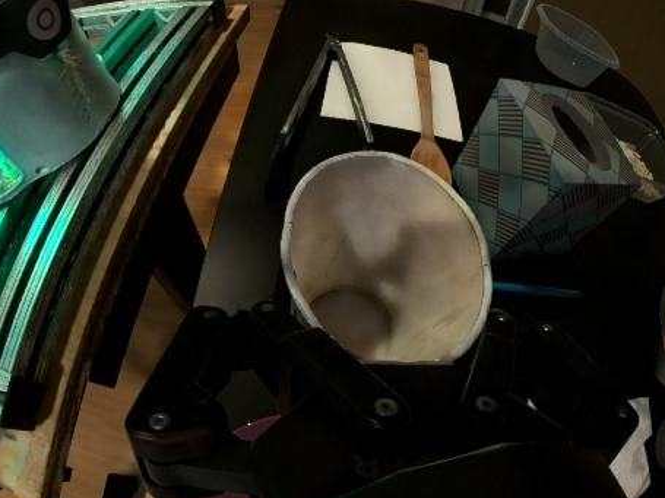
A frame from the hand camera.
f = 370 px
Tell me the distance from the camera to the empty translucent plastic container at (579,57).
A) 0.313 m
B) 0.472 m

B

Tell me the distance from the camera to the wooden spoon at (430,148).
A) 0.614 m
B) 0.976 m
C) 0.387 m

C

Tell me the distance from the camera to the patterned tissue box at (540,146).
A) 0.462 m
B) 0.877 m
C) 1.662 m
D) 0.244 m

D

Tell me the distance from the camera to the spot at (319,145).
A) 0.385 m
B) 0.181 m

A

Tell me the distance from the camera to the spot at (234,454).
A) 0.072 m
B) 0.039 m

A

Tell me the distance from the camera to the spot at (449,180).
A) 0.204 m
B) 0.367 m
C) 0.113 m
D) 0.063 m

B

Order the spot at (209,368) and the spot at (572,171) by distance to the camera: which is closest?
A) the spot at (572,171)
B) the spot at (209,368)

B

